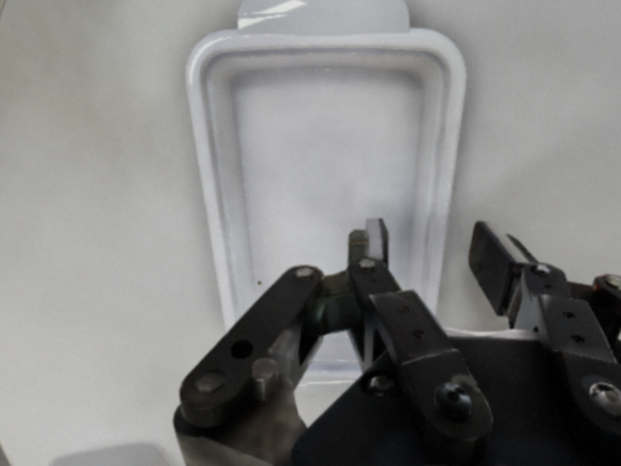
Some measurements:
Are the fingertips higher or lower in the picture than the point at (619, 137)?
lower
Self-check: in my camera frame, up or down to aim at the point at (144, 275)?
down
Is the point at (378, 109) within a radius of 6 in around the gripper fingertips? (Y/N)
Y
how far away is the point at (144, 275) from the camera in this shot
about 8.2 in
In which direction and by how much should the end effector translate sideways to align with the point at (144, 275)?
5.4 in left
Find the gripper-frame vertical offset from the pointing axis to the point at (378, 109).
2.0 in up
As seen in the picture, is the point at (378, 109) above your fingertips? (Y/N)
Y
